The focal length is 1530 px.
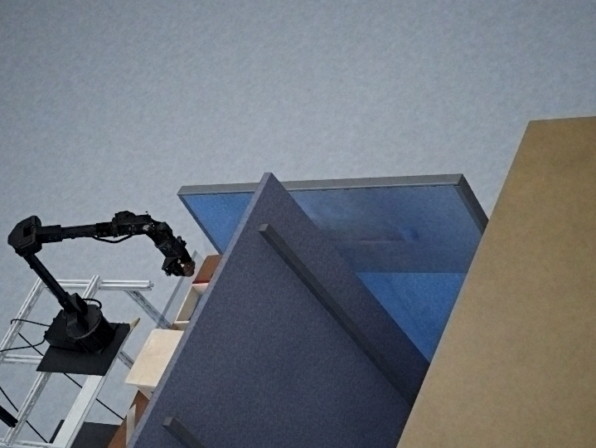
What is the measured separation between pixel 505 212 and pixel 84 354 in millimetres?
1121

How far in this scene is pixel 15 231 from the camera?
11.527ft

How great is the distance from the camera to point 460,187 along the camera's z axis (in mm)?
3331

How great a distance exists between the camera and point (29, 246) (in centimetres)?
346.0

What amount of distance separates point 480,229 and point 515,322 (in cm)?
38.1

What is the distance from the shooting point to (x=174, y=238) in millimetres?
3558

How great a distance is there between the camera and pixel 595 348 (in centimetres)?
292.1

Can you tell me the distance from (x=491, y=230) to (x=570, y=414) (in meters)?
0.554

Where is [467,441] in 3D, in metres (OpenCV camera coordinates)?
(0.328, 0.419, 2.942)

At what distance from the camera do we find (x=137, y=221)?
3513mm

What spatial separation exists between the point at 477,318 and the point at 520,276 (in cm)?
12.5

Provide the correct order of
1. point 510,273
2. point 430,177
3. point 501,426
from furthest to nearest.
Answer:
1. point 430,177
2. point 510,273
3. point 501,426

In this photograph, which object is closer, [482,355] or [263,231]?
[482,355]

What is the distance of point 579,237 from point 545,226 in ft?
0.305

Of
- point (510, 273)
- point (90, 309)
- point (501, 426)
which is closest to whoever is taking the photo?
point (501, 426)

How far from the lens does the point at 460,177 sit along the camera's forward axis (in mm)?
3333

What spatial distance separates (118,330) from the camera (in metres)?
3.725

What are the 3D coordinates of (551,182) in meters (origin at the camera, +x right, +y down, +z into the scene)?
(0.544, -0.088, 3.273)

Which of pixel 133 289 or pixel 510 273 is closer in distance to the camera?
pixel 510 273

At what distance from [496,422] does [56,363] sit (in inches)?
50.76

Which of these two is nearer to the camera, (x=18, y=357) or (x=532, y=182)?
(x=532, y=182)

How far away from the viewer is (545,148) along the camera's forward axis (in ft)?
10.991

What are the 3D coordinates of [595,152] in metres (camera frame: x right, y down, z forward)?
(0.636, -0.153, 3.260)
